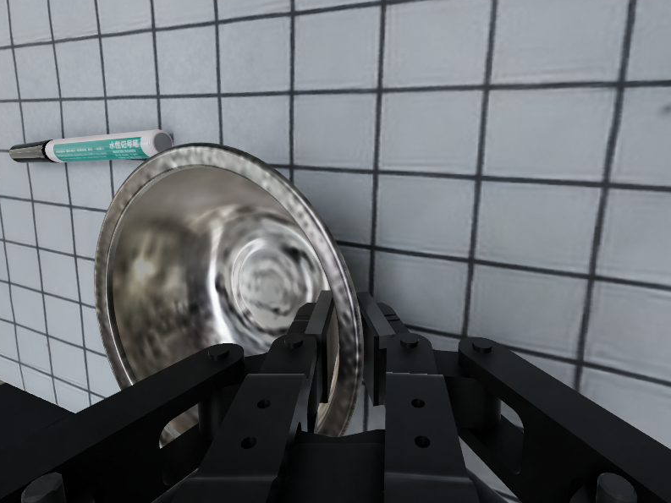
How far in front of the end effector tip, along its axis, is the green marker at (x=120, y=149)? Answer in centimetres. 9.2 cm
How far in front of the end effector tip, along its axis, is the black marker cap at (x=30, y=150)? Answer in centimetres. 12.7 cm
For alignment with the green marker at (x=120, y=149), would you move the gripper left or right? Left
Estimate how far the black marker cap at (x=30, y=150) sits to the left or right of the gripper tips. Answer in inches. Left by 8.9 in
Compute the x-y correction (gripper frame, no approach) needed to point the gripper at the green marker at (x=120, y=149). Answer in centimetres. Left by 14.0 cm / up by 6.5 cm
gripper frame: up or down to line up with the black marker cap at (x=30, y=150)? Up
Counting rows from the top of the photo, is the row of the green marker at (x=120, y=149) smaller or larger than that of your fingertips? Smaller
